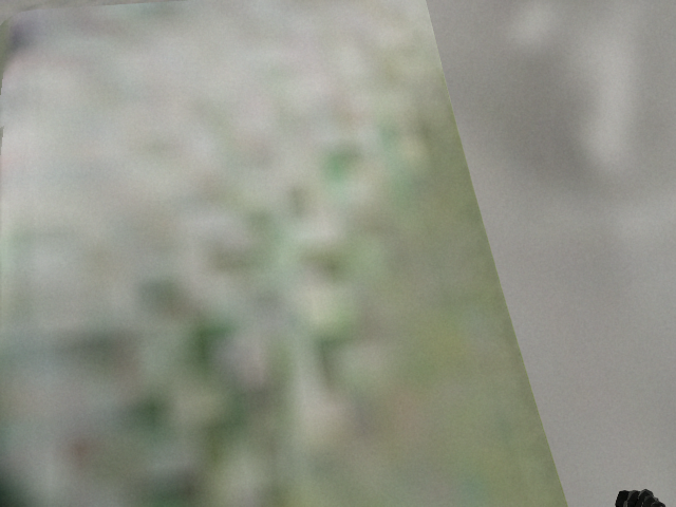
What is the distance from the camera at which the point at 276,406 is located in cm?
7.4

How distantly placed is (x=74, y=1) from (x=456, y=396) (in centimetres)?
13.7

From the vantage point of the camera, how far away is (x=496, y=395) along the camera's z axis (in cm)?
7.9

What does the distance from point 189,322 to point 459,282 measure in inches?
1.30

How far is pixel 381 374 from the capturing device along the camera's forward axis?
0.08 meters

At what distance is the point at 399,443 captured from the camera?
0.246ft

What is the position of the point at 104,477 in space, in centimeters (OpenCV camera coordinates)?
(-2.4, 2.3, 6.9)

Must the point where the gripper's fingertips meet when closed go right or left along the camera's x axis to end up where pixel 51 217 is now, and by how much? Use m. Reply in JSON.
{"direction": "left", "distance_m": 0.026}

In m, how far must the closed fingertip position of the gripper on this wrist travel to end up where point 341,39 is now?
0.07

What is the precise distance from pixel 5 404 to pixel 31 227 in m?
0.02

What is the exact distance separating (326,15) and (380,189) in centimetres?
2.9

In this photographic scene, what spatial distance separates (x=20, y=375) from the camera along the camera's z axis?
0.07 m

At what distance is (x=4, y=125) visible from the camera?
83 mm

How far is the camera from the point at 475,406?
78 millimetres

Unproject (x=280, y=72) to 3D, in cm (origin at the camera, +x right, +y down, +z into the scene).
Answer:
(-0.8, -2.4, 9.2)

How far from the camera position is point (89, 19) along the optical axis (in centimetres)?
9.0

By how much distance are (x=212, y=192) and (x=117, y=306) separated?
0.02 metres

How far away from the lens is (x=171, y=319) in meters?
0.08

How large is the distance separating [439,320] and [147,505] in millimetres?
38

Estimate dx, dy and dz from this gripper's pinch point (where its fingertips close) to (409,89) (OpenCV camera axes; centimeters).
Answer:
(1.7, -6.3, 0.0)

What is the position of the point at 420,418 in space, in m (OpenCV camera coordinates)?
(0.009, 0.019, 0.077)
